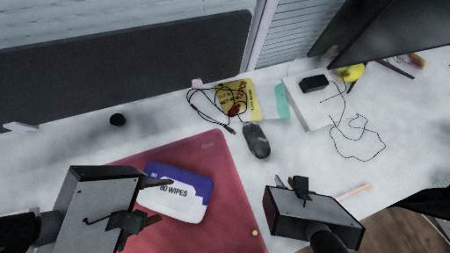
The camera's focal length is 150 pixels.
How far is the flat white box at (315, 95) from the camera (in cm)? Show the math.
Actual size ≈ 22.2 cm
Edges: (303, 72), (331, 123)
Size in the image = √((331 − 303)² + (123 − 72)²) = 58 px
Distance from the camera = focal length × actual size ÷ size in the image = 150 × 22.2 ÷ 58 = 57.4 cm
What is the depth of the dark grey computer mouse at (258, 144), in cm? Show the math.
Actual size ≈ 13.1 cm
Edges: (247, 122), (265, 157)
Size in the image = √((265 − 247)² + (157 − 122)²) = 39 px
Distance from the camera = focal length × actual size ÷ size in the image = 150 × 13.1 ÷ 39 = 50.4 cm
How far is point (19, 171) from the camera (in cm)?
43.3
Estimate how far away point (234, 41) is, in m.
0.421
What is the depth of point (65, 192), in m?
0.194
